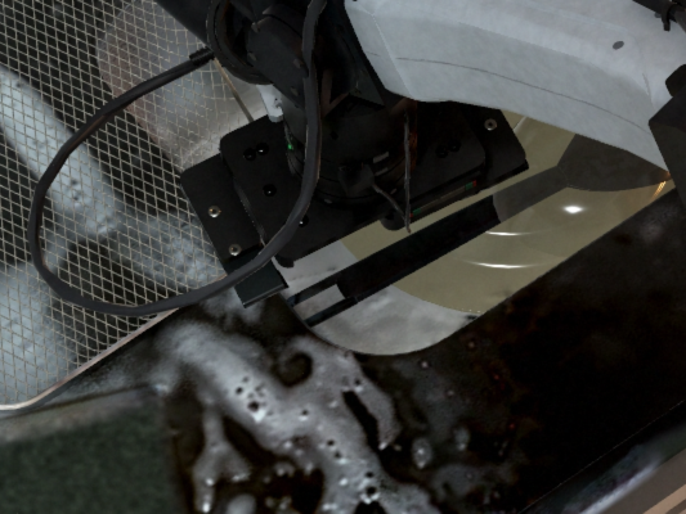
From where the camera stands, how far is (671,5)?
981 mm

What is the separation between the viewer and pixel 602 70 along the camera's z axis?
994 mm

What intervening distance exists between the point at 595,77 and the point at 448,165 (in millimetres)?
279

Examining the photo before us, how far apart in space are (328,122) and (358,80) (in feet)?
0.210

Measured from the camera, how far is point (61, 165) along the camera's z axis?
50.37 inches

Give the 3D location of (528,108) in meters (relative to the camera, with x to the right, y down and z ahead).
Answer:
(0.067, -0.054, 1.056)

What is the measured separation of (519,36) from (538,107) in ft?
0.112

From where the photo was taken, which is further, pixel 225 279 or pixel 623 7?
pixel 225 279

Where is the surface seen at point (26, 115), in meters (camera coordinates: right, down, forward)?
(-0.161, -0.072, 1.493)

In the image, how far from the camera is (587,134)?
1038 millimetres

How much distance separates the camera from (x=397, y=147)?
122.4cm

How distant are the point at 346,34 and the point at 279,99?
0.186m

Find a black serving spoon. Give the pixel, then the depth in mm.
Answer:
(417, 244), 1547 mm

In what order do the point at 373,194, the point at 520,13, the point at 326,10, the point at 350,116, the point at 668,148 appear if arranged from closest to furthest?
the point at 668,148
the point at 520,13
the point at 326,10
the point at 350,116
the point at 373,194

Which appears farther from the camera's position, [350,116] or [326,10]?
[350,116]

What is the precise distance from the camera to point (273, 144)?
128.2cm

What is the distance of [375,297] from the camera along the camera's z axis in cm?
156.9

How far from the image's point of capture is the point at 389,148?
1218mm
